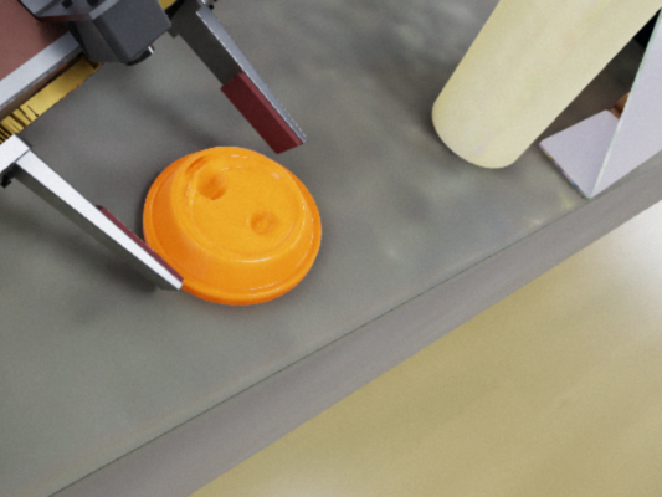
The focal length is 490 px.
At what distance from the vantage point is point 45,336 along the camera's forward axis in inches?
7.95

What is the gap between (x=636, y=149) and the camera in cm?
36.5

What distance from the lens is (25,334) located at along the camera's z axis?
20.0cm

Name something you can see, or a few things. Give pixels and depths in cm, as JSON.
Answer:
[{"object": "pale lavender folded panel", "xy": [656, 90], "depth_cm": 32.9}, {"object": "cream candle", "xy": [486, 122], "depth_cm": 31.1}]

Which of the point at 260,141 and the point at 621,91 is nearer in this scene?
the point at 260,141

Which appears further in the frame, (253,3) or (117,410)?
(253,3)

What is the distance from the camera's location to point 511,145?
1.059 feet

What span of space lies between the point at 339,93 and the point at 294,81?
0.103 feet

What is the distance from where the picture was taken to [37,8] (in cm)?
16.4

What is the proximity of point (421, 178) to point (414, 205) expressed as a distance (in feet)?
0.081

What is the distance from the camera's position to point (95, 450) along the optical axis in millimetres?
187

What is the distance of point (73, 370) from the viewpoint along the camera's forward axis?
0.199m

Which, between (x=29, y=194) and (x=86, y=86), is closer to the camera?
(x=29, y=194)

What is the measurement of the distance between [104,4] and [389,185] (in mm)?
193

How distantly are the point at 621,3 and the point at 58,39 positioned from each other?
0.249 metres

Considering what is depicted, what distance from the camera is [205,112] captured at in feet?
0.949

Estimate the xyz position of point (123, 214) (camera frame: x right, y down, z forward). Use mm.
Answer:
(-102, -17, 240)

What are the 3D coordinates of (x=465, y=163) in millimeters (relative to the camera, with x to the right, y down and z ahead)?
(92, -59, 338)
